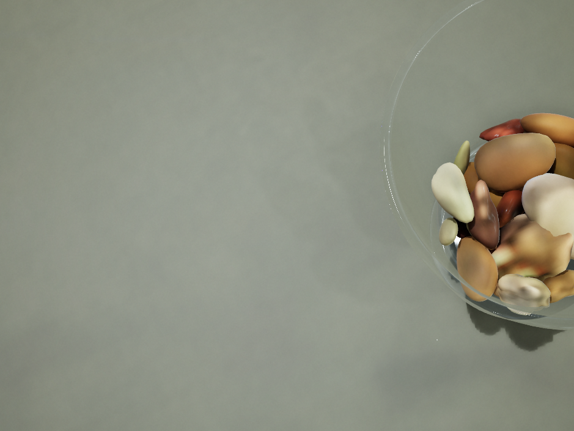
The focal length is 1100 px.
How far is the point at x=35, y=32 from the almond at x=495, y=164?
Approx. 146 mm.
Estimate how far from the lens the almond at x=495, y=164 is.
Approx. 279 mm.
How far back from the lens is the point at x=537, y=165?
Approx. 276 mm.
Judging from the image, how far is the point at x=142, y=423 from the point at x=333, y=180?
Approx. 87 mm.
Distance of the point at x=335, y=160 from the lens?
Approx. 315 mm.
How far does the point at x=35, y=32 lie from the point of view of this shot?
Approx. 332 mm.
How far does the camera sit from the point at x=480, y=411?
Approx. 295 mm.
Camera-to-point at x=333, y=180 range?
Approx. 314 mm.
